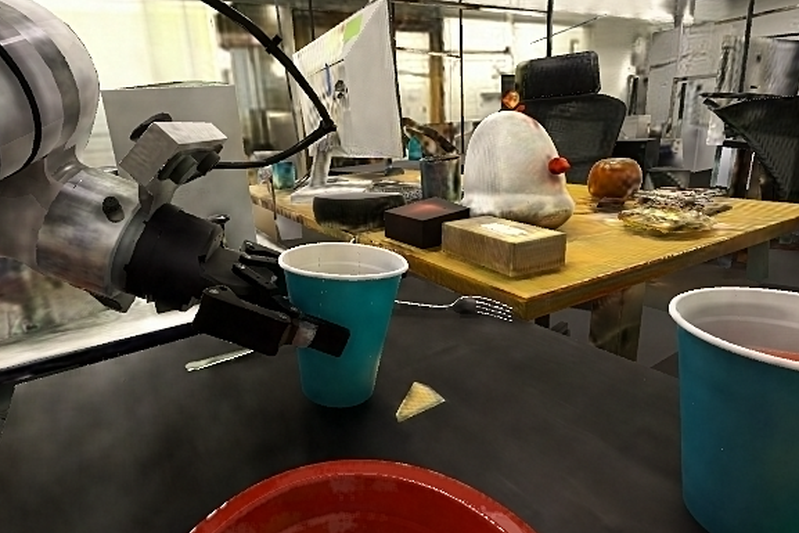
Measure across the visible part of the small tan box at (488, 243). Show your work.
Real span ≈ 17.9 cm
Edge pixels: (442, 233), (564, 260)
Span in the image = √((564 − 442)² + (260 − 233)²) = 125 px
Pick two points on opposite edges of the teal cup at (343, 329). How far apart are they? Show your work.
Real span ≈ 13.6 cm
Edge pixels: (343, 242), (343, 407)
Span in the image = 407 − 242 = 165 px
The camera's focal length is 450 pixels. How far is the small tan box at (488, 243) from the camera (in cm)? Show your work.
Depth = focal length × real span ÷ span in the image = 450 × 17.9 ÷ 125 = 64.4 cm
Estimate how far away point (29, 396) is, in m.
0.418
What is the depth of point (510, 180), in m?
0.712
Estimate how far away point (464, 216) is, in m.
0.733
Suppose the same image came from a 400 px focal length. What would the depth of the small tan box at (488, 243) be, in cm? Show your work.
Depth = focal length × real span ÷ span in the image = 400 × 17.9 ÷ 125 = 57.3 cm
